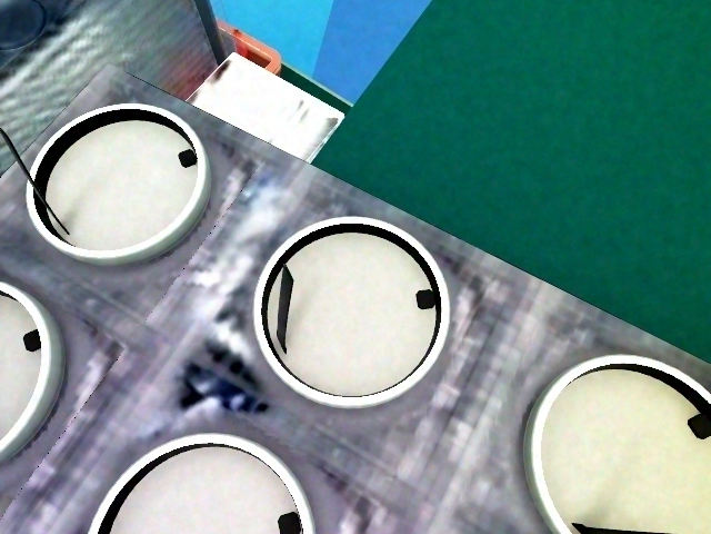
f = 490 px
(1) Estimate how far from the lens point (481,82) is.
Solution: 0.247 meters from the camera.
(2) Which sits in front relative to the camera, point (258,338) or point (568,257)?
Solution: The closer one is point (258,338).
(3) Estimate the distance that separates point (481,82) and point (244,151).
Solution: Roughly 0.152 meters in a straight line.
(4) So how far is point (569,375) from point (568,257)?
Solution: My estimate is 0.112 meters.
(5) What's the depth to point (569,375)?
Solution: 0.114 meters or so.
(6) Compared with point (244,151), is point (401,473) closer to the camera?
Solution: Yes
